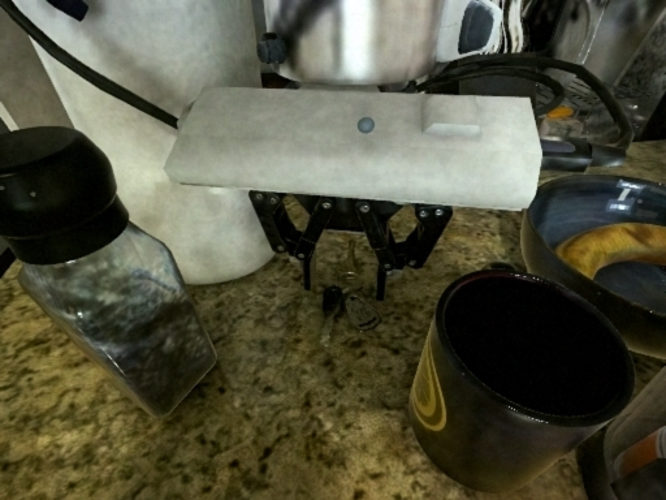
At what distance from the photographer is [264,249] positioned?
0.320m

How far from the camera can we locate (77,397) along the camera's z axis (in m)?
0.235

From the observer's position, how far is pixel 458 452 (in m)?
0.173

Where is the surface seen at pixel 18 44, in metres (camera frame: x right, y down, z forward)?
(-0.224, -0.146, 0.241)

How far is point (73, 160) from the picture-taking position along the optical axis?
13.1 cm

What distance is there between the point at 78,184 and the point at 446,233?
1.054 feet

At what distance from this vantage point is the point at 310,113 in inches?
4.86

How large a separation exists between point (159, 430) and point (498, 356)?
0.752 ft

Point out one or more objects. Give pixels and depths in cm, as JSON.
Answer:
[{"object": "clear bottle", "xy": [156, 345], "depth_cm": 19.3}, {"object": "keys", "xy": [354, 305], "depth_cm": 28.9}]

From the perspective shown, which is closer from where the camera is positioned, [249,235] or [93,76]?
[93,76]

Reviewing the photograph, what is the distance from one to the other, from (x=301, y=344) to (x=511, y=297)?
15.3 cm

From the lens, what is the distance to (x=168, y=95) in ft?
0.669

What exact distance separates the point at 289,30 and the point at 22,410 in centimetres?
29.1

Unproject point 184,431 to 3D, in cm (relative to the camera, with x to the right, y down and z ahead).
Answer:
(-9.6, 11.7, 21.8)

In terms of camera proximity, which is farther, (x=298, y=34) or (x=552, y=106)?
(x=552, y=106)

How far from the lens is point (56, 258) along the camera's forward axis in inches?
5.58

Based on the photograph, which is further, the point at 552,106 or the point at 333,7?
the point at 552,106

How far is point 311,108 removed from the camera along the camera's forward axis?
12.5cm
